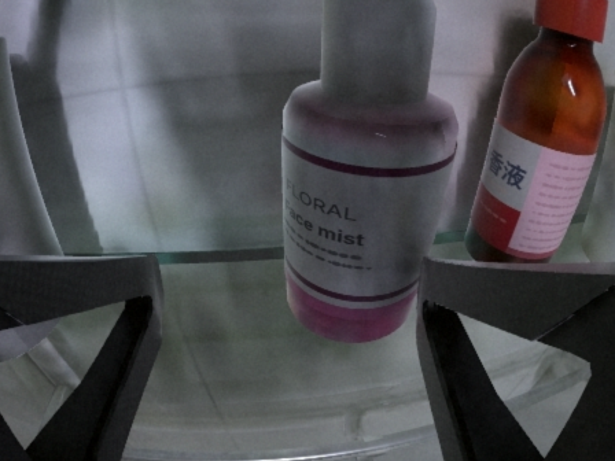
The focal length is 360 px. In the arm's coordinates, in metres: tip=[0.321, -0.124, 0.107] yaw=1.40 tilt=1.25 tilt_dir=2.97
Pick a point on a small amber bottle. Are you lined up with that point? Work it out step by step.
Small amber bottle: pixel (538, 144)
Spot straight below the gripper: (288, 351)
Offset right in the image ≈ 0.075 m
Offset up in the image ≈ 0.027 m
Image right, in the arm's axes = (cos(yaw), sin(yaw)) = (cos(1.40), sin(1.40)) = (0.170, 0.985)
Image up, in the arm's axes = (-sin(yaw), cos(yaw)) = (-0.985, 0.170)
Move = offset right * image right + offset up * image up = 0.075 * (0.170, 0.985) + 0.027 * (-0.985, 0.170) = (-0.014, 0.078) m
Goal = tip + move = (0.321, -0.124) + (-0.014, 0.078) = (0.307, -0.046) m
Length of the move = sqrt((-0.014)^2 + 0.078^2) = 0.079 m
Lined up (within 0.02 m)? 0.079 >= 0.02, so no
